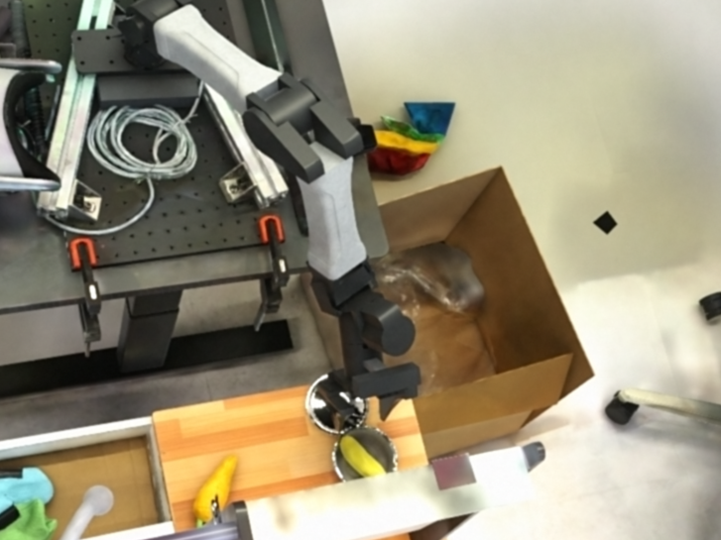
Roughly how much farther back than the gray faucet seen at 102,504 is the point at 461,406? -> Close to 0.64 m.
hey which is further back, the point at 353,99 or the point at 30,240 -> The point at 353,99 is further away.
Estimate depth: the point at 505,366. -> Approximately 2.36 m.
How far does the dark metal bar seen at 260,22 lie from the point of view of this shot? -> Estimated at 1.73 m.
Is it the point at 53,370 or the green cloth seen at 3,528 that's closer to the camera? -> The green cloth seen at 3,528 is nearer.
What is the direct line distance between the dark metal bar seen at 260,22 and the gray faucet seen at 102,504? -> It's about 0.78 m.
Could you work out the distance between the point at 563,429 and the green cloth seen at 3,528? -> Around 1.29 m, point to point.
